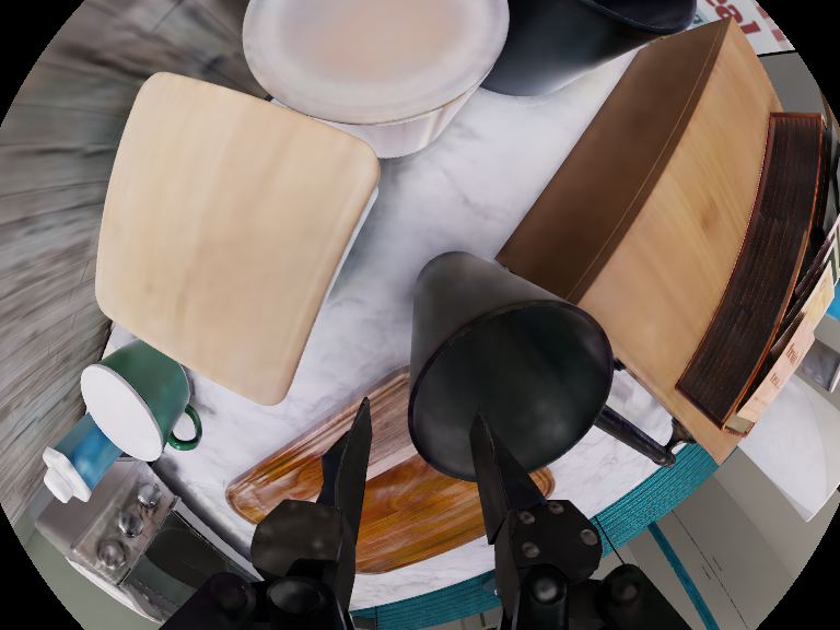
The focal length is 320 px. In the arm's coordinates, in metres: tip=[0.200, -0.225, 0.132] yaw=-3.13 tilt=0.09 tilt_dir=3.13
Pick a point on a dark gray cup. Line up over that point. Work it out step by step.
Dark gray cup: pixel (470, 300)
Where the gripper would land: (415, 372)
Error right in the image: about 0.020 m
Error up in the image: about 0.045 m
Image right, in the arm's axes = (cos(yaw), sin(yaw)) = (cos(-3.13), sin(-3.13)) = (-1.000, -0.012)
Image up, in the arm's axes = (-sin(yaw), cos(yaw)) = (0.012, -1.000)
Move = error right * image right + error up * image up = 0.020 * (-1.000, -0.012) + 0.045 * (0.012, -1.000) = (-0.019, -0.045) m
Goal = tip + move = (0.200, -0.225) + (-0.019, -0.045) = (0.181, -0.270) m
Length of the move = sqrt((-0.019)^2 + (-0.045)^2) = 0.049 m
Lined up before moving (within 0.02 m)? 0.049 >= 0.02, so no
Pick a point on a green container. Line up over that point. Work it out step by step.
Green container: pixel (173, 400)
Where the gripper would land: (415, 372)
Error right in the image: about -0.232 m
Error up in the image: about -0.079 m
Image right, in the arm's axes = (cos(yaw), sin(yaw)) = (cos(-3.13), sin(-3.13)) = (-1.000, -0.012)
Image up, in the arm's axes = (-sin(yaw), cos(yaw)) = (0.012, -1.000)
Move = error right * image right + error up * image up = -0.232 * (-1.000, -0.012) + (-0.079) * (0.012, -1.000) = (0.231, 0.082) m
Goal = tip + move = (0.200, -0.225) + (0.231, 0.082) = (0.431, -0.143) m
Length of the move = sqrt(0.231^2 + 0.082^2) = 0.245 m
Lined up before moving (within 0.02 m)? 0.245 >= 0.02, so no
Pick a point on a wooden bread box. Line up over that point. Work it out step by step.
Wooden bread box: pixel (645, 203)
Where the gripper would land: (415, 372)
Error right in the image: about 0.114 m
Error up in the image: about 0.090 m
Image right, in the arm's axes = (cos(yaw), sin(yaw)) = (cos(-3.13), sin(-3.13)) = (-1.000, -0.012)
Image up, in the arm's axes = (-sin(yaw), cos(yaw)) = (0.012, -1.000)
Move = error right * image right + error up * image up = 0.114 * (-1.000, -0.012) + 0.090 * (0.012, -1.000) = (-0.113, -0.091) m
Goal = tip + move = (0.200, -0.225) + (-0.113, -0.091) = (0.087, -0.316) m
Length of the move = sqrt((-0.113)^2 + (-0.091)^2) = 0.145 m
Lined up before moving (within 0.02 m)? 0.145 >= 0.02, so no
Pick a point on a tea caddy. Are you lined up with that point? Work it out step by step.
Tea caddy: pixel (745, 336)
Where the gripper would land: (415, 372)
Error right in the image: about 0.203 m
Error up in the image: about 0.026 m
Image right, in the arm's axes = (cos(yaw), sin(yaw)) = (cos(-3.13), sin(-3.13)) = (-1.000, -0.012)
Image up, in the arm's axes = (-sin(yaw), cos(yaw)) = (0.012, -1.000)
Move = error right * image right + error up * image up = 0.203 * (-1.000, -0.012) + 0.026 * (0.012, -1.000) = (-0.203, -0.028) m
Goal = tip + move = (0.200, -0.225) + (-0.203, -0.028) = (-0.003, -0.253) m
Length of the move = sqrt((-0.203)^2 + (-0.028)^2) = 0.205 m
Lined up (within 0.02 m)? 0.205 >= 0.02, so no
